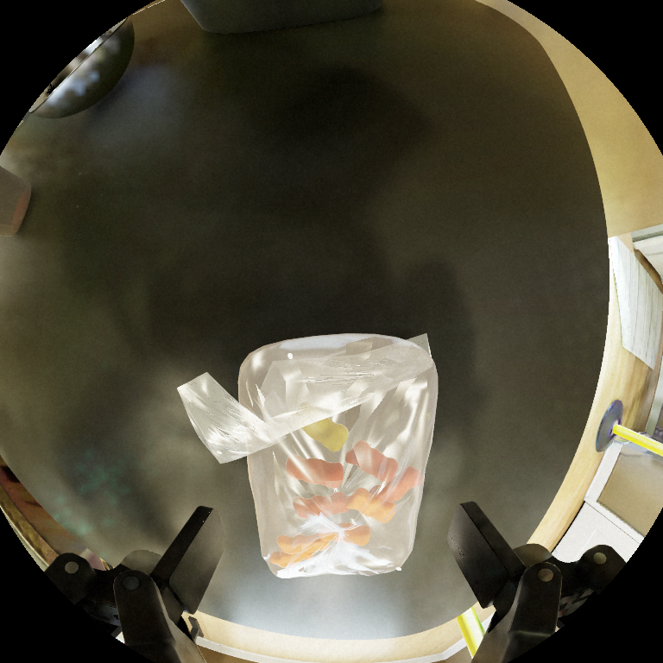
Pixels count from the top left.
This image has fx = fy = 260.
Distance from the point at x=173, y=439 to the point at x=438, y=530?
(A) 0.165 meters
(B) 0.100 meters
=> A
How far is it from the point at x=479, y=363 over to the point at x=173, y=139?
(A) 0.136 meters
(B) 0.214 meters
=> B
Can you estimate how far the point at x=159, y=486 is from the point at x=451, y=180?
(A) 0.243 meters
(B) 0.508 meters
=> A
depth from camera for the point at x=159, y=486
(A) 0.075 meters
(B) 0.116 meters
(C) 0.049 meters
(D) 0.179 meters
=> B
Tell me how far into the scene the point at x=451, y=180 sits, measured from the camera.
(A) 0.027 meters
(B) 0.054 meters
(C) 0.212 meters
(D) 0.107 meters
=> D
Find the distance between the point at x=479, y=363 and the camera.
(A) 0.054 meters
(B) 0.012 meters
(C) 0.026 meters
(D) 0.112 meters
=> D
